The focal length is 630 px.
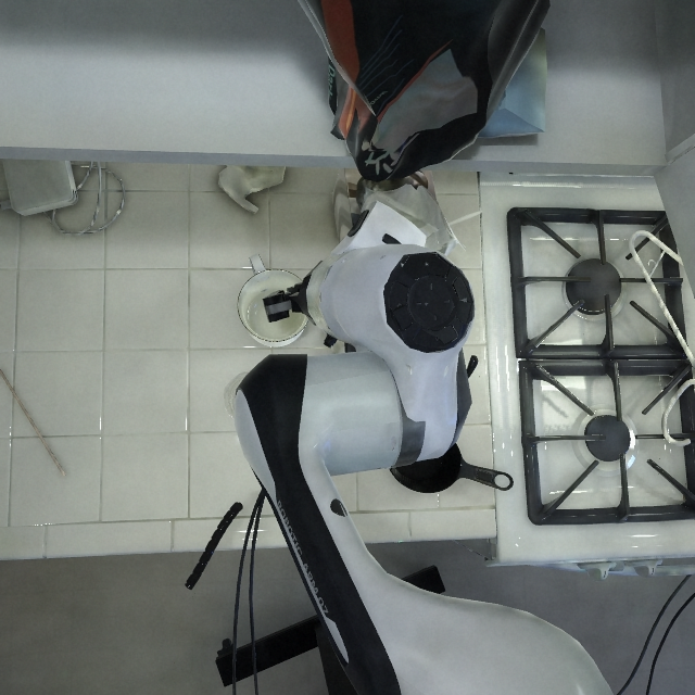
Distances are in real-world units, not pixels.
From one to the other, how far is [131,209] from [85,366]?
0.733 ft

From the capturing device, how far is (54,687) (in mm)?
1605

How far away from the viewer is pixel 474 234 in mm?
909

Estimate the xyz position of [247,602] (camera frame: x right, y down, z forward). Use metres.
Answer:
(-0.269, 0.683, 1.681)

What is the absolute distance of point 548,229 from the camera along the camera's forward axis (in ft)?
2.97

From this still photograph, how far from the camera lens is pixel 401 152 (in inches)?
13.74

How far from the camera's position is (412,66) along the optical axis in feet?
0.99

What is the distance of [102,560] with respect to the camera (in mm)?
1655

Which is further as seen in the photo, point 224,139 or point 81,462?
point 81,462

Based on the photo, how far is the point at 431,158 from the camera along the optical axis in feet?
1.20

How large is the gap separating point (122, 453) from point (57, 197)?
0.34 metres

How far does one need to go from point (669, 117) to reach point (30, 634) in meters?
1.81

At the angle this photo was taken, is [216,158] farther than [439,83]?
Yes

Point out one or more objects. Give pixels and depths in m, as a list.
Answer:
- burner grate [590, 516]: 0.871 m
- stove grate [656, 220]: 0.952 m
- black container [452, 460]: 0.837 m

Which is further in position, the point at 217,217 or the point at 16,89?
the point at 217,217

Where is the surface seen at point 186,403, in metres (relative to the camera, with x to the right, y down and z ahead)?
(-0.215, 0.075, 0.836)

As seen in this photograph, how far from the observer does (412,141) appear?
34.9 cm

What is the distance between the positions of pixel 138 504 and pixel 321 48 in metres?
0.62
